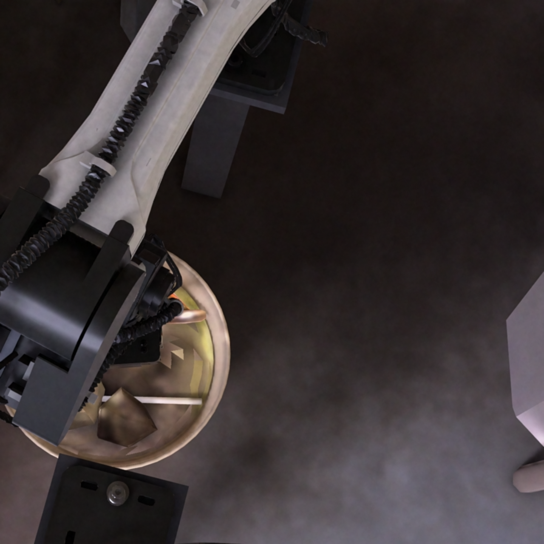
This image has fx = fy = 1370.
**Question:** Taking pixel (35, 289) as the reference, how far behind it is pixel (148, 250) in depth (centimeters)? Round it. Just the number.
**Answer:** 27

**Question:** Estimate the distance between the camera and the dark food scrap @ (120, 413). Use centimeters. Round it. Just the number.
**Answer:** 124

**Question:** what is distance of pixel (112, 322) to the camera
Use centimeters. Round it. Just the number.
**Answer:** 71

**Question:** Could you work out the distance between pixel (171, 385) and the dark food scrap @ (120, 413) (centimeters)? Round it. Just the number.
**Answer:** 5

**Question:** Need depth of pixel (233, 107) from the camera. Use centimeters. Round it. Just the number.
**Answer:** 115

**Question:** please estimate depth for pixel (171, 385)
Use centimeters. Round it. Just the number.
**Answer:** 126

